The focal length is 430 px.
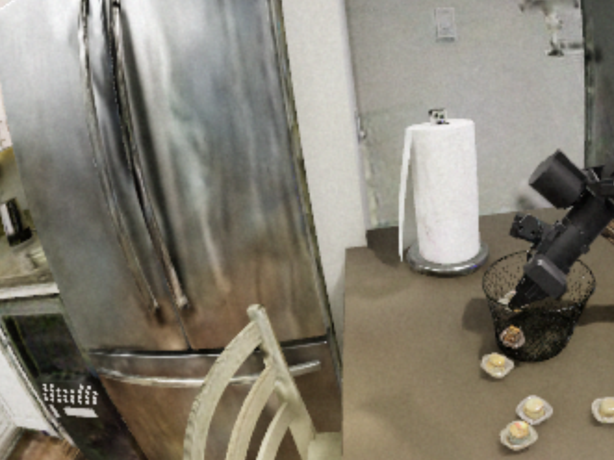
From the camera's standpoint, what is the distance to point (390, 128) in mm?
1622

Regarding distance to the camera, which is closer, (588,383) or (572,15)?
(588,383)

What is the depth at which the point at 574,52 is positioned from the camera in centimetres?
138.7

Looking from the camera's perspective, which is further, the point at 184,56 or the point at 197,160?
the point at 197,160

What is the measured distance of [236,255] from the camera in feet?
3.43

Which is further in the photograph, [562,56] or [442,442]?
[562,56]

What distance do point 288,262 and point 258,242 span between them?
0.09 m

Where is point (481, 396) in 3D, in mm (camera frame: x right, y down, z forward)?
(234, 231, 521)

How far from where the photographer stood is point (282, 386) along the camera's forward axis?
83.1 cm

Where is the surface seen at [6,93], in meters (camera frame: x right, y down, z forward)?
(-0.883, -0.385, 0.987)

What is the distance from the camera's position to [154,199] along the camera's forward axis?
1.01m

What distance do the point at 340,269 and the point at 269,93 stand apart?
0.48 m

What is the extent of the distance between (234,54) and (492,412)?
842mm

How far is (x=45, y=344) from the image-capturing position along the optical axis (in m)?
1.45

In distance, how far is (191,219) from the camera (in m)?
1.02

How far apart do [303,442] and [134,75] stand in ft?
3.01

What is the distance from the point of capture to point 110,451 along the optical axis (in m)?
1.51
